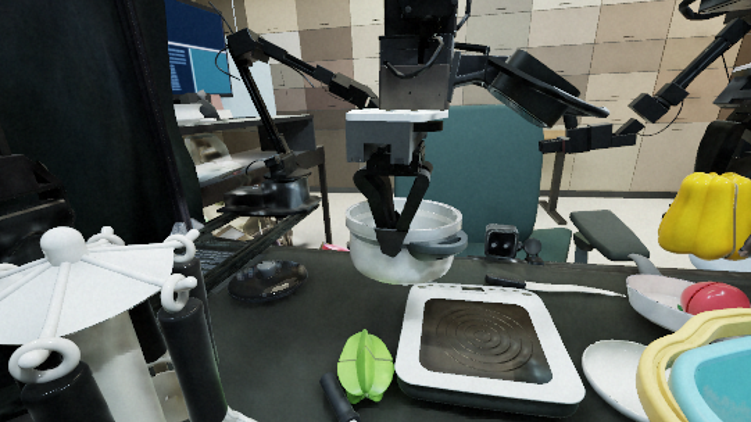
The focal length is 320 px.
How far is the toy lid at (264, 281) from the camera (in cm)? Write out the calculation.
Physical size ~ 11.1 cm
Endpoints: (229, 281), (305, 281)
Size in pixels = 305 - 229 = 76 px
Distance from the camera = focal length * physical size / size in pixels = 320 * 11.1 / 76 = 46.7 cm
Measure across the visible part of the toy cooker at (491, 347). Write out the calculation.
Physical size ~ 15.3 cm
Endpoints: (400, 336), (569, 357)
Size in pixels = sqrt((569 - 400)**2 + (357 - 336)**2) = 170 px
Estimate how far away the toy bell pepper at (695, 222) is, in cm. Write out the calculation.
Physical size ~ 5.6 cm
Endpoints: (694, 255), (698, 172)
Size in pixels = sqrt((698 - 694)**2 + (255 - 172)**2) = 83 px
Distance from the camera = focal length * physical size / size in pixels = 320 * 5.6 / 83 = 21.6 cm
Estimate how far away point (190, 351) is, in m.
0.12
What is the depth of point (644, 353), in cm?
16.3
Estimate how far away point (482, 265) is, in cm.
51.8
